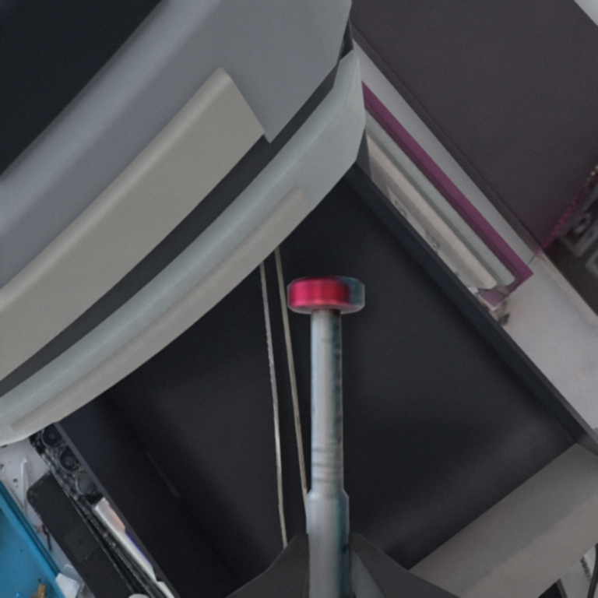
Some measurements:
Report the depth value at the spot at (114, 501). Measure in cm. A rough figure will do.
16 cm
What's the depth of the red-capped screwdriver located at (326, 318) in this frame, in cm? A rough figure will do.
14 cm
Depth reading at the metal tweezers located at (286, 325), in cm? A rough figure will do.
18 cm
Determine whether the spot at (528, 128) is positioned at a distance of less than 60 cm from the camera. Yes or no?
Yes
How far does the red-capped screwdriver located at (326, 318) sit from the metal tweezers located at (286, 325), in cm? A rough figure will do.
4 cm
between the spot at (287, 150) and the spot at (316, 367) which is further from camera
The spot at (316, 367)
